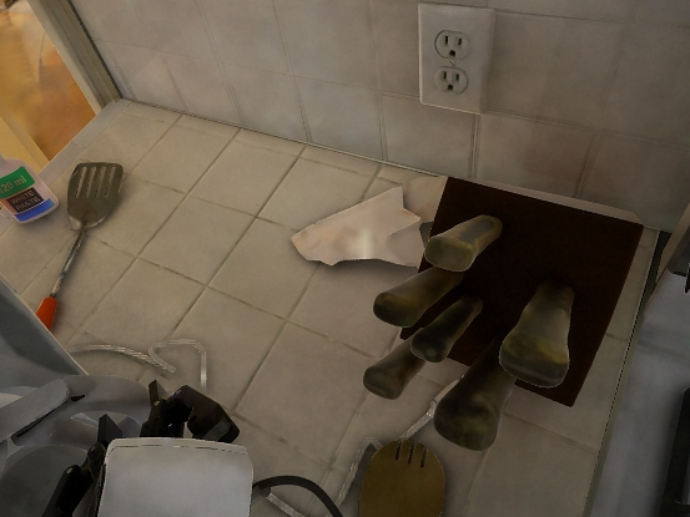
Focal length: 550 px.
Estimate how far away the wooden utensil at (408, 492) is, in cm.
44.5
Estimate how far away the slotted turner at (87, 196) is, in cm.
74.4
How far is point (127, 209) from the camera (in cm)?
74.2
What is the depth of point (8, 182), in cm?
71.1
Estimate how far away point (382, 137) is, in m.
0.662
